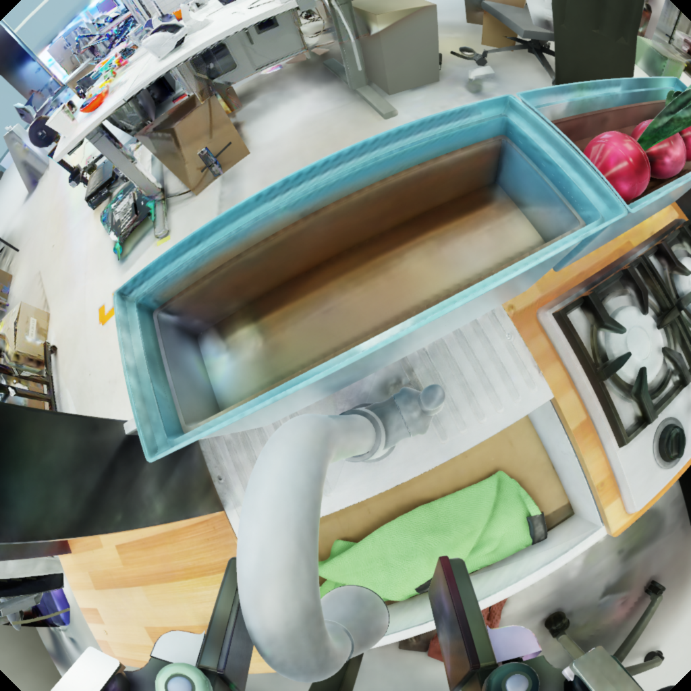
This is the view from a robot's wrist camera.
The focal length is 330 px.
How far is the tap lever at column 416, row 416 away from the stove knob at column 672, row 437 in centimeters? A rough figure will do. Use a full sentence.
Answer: distance from the tap lever at column 416, row 416 to the stove knob at column 672, row 437 is roughly 26cm
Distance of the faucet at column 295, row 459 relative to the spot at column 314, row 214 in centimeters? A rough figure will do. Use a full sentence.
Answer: The faucet at column 295, row 459 lies at a distance from the spot at column 314, row 214 of about 13cm.
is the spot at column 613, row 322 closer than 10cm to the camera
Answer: No.
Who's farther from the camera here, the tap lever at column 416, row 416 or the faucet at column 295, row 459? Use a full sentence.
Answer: As for the tap lever at column 416, row 416 and the faucet at column 295, row 459, the farther away is the tap lever.
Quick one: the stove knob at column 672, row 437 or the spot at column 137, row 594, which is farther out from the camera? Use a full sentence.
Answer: Of the spot at column 137, row 594 and the stove knob at column 672, row 437, the camera is farther from the spot at column 137, row 594.
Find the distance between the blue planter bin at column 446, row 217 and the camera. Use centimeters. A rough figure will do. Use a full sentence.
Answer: The depth of the blue planter bin at column 446, row 217 is 19cm.
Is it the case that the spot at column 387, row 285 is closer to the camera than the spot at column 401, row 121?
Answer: Yes.
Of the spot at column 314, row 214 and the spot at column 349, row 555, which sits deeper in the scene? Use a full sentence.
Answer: Of the pair the spot at column 314, row 214 and the spot at column 349, row 555, the one farther out is the spot at column 349, row 555.
